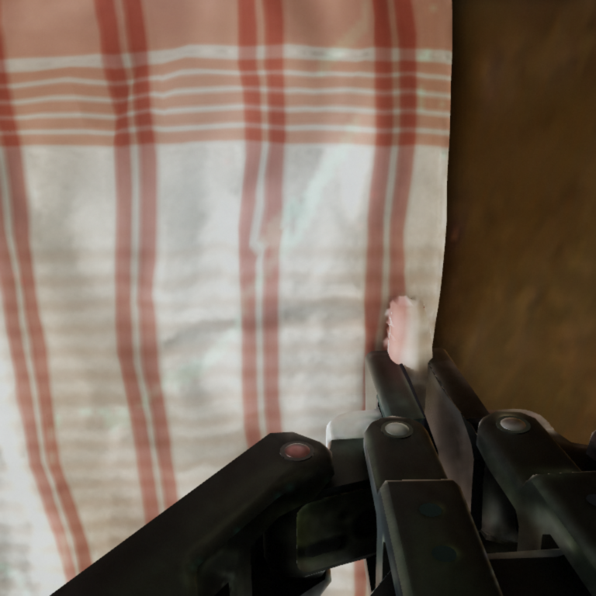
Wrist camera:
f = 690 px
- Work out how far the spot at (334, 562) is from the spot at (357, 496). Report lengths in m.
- Around 0.013 metres
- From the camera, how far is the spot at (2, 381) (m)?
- Around 0.167 metres
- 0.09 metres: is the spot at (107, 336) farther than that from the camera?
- Yes
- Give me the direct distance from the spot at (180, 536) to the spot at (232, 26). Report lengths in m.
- Around 0.102 metres
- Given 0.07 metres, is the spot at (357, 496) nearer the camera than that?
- No
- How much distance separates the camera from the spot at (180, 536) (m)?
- Around 0.096 metres
